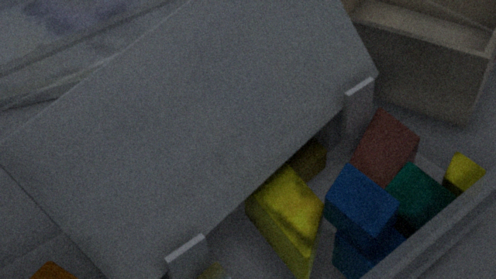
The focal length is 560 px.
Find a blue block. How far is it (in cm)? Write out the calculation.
Position in the image: (354, 198)
Endpoints: (330, 187), (389, 232)
Span in pixels = √((389 − 330)² + (232 − 187)²) = 74 px
Physical span ≈ 3.8 cm
Distance from the camera = focal length × physical span / span in pixels = 560 × 3.8 / 74 = 28.8 cm
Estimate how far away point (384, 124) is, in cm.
37.4
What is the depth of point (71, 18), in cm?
50.6
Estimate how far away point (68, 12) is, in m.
0.512
